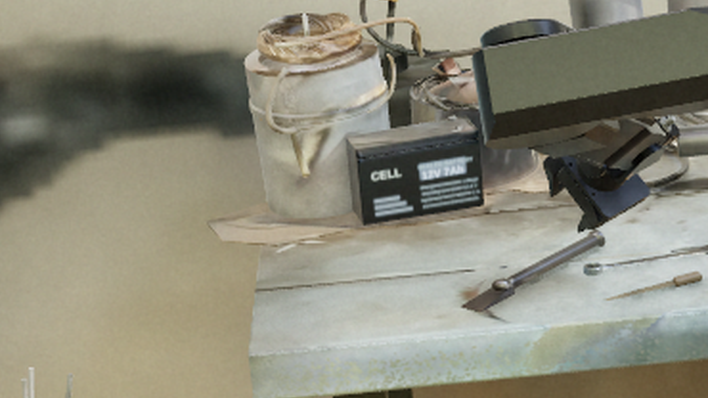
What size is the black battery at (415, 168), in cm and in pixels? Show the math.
True size ≈ 15.6 cm
Edge pixels: (350, 180), (479, 158)
Size in pixels = √((479 − 350)² + (180 − 158)²) = 131 px
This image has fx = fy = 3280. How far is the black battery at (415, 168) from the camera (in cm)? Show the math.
Depth = focal length × true size ÷ size in pixels = 3280 × 15.6 ÷ 131 = 390.6 cm
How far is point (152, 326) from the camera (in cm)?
469.2
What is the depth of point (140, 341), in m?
4.699
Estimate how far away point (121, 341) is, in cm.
469.8
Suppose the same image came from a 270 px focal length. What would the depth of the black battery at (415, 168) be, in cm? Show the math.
Depth = focal length × true size ÷ size in pixels = 270 × 15.6 ÷ 131 = 32.2 cm
